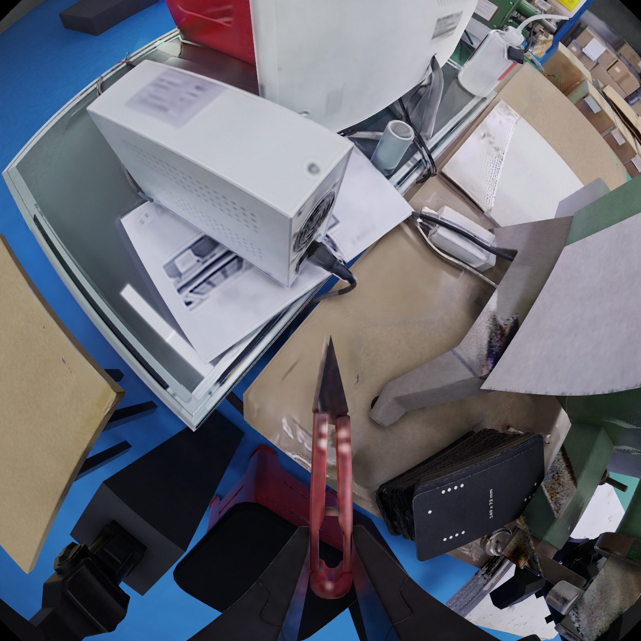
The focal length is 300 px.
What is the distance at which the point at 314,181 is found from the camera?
0.165 metres

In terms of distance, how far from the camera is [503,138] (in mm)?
436

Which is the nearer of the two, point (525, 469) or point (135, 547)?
point (525, 469)

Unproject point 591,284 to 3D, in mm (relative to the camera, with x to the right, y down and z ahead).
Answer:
(221, -29, 175)

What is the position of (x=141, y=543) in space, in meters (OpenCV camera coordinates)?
(-0.236, 0.294, 0.272)

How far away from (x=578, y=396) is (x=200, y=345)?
35.9 cm

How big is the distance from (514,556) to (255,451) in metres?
0.963

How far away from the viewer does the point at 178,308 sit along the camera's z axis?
11.73 inches

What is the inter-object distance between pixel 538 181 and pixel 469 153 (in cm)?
17.0

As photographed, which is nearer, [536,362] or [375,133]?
[536,362]

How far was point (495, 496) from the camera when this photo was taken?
0.675 feet

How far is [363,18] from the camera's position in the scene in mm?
134

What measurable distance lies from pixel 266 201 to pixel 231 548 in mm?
679

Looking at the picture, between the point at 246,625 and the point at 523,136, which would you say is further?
the point at 523,136

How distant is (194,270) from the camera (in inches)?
12.05

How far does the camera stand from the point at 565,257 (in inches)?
9.13

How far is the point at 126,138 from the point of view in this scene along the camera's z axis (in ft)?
0.569
